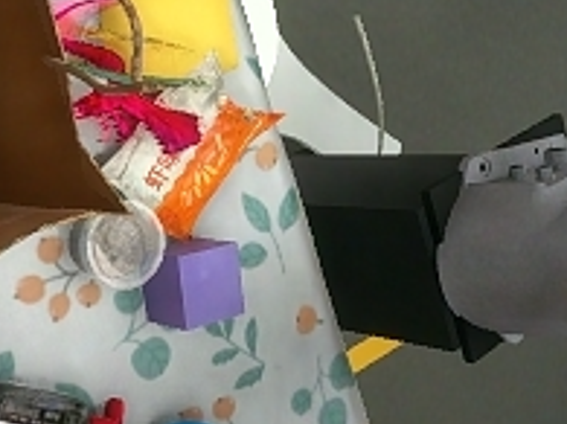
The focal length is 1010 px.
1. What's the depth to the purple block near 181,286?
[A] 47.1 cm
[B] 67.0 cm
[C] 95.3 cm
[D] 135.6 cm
[B] 67.0 cm
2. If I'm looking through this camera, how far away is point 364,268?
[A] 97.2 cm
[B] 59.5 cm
[A] 97.2 cm
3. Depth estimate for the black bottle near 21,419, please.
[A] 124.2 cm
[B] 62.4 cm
[B] 62.4 cm
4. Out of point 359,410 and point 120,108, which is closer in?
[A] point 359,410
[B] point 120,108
[B] point 120,108
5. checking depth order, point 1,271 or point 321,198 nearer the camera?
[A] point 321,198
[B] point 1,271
[B] point 1,271
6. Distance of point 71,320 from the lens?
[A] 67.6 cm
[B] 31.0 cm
[A] 67.6 cm
